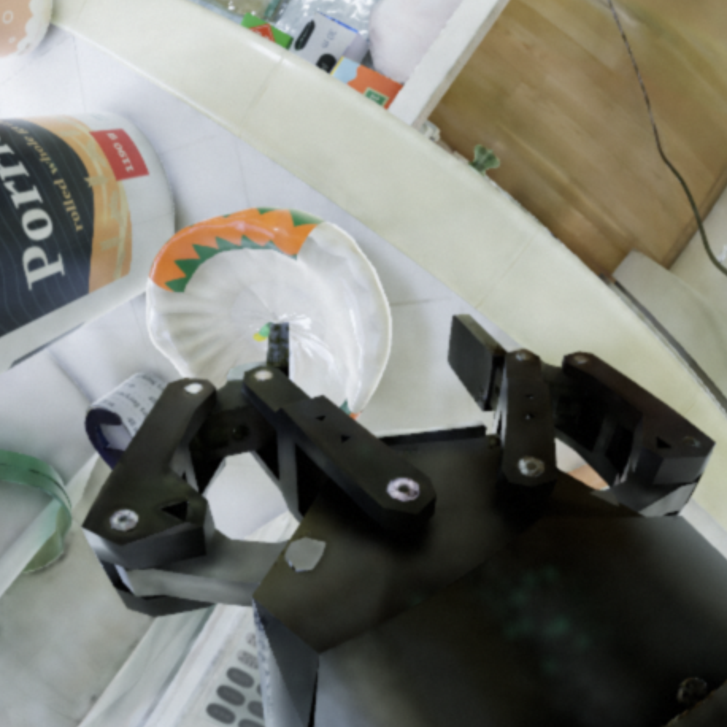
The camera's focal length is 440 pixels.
1. Estimate the distance between the camera and the spot at pixel (x=456, y=24). Give it in m. A rough figure will do.
about 0.24 m
2. distance from camera to the spot at pixel (x=548, y=308)? Give it in m. A rough figure will do.
about 0.22 m
3. please estimate depth for the spot at pixel (x=708, y=497)
Give it in m. A rough figure will do.
about 0.25 m
4. From this vantage point, how far off is the spot at pixel (x=91, y=202)? Give it in m. A rough figure will do.
about 0.17 m
5. For the log: distance between the spot at pixel (x=708, y=497) and the spot at pixel (x=548, y=308)? Give it in m. A rough figure will do.
about 0.21 m
6. Where along the depth axis is the spot at pixel (x=683, y=329), counting from the camera? Give it in m. A rough figure will do.
about 0.68 m
7. what is distance of the spot at pixel (x=561, y=627) to the camera
Give it in m. A rough figure will do.
about 0.03 m
8. Please report the distance between the lens and the spot at pixel (x=534, y=488). Give it in m. A rough figure will do.
about 0.08 m
